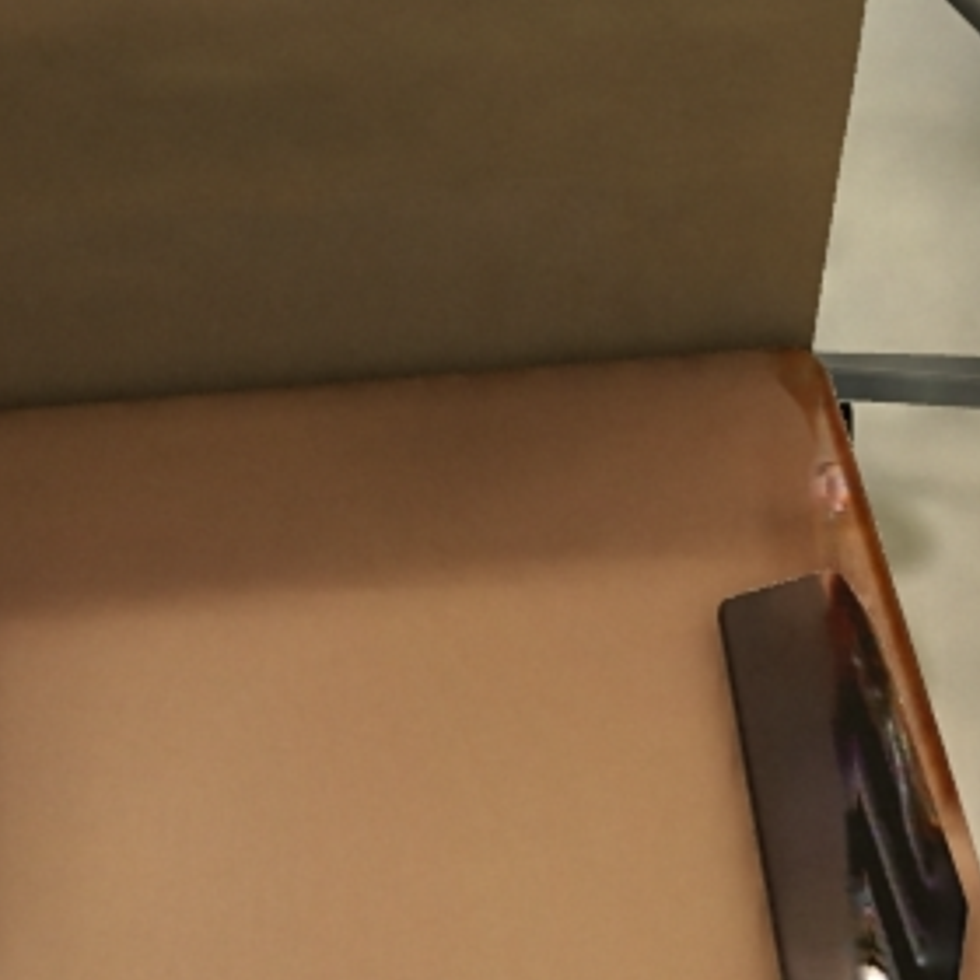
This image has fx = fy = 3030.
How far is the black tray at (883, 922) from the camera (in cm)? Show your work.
Physical span ≈ 7.8 cm
Opposite edges: (756, 832), (933, 801)
Apparent span = √((933 − 756)² + (832 − 801)²) = 180 px
Distance = focal length × physical span / apparent span = 3030 × 7.8 / 180 = 131.3 cm
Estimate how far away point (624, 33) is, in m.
1.359
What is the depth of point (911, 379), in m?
2.271
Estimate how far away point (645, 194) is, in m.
1.434
